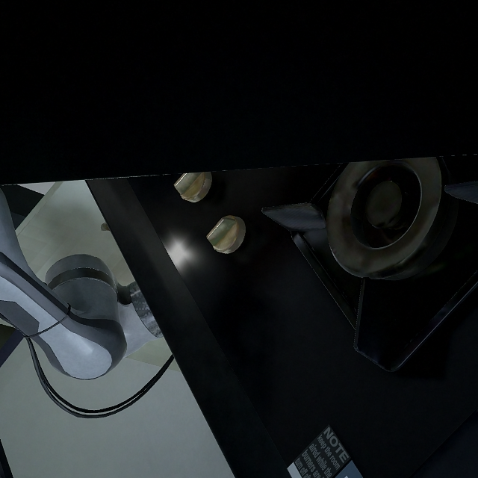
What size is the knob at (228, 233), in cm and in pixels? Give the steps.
Physical size ≈ 4.4 cm
Endpoints: (215, 250), (241, 218)
Apparent size = sqrt((241 - 215)^2 + (250 - 218)^2) = 41 px
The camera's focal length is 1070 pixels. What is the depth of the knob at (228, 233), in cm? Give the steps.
Depth = focal length * physical size / apparent size = 1070 * 4.4 / 41 = 114.8 cm
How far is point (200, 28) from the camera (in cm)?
45.2
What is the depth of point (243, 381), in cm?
109.3
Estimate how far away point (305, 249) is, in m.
1.066
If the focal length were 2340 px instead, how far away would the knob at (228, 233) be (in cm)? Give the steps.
Depth = focal length * physical size / apparent size = 2340 * 4.4 / 41 = 251.1 cm
